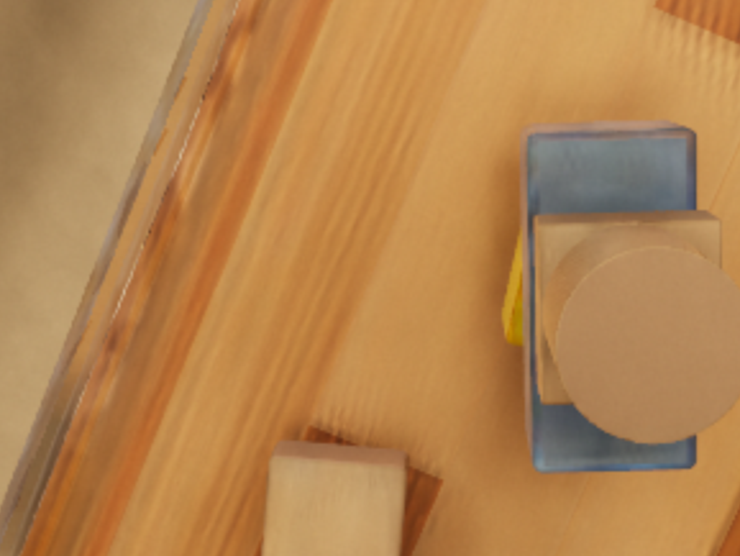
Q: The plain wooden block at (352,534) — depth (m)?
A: About 0.310 m.
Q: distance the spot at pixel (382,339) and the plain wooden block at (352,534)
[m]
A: They're about 0.042 m apart.
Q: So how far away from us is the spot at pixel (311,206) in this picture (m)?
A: That's 0.317 m.
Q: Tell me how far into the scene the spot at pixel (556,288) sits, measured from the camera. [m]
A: About 0.229 m.
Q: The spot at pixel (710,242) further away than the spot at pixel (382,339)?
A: nope
